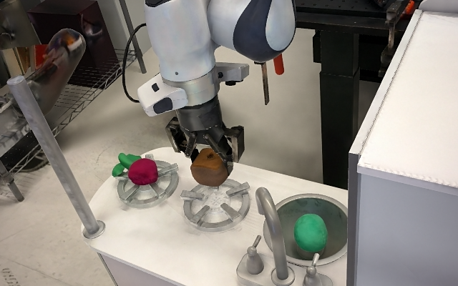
- How wide does the hand have to open to take the green ball? Roughly is fine.
- 0.06 m
- So how far away from us is the green ball in this picture? Roughly is fine.
- 0.83 m
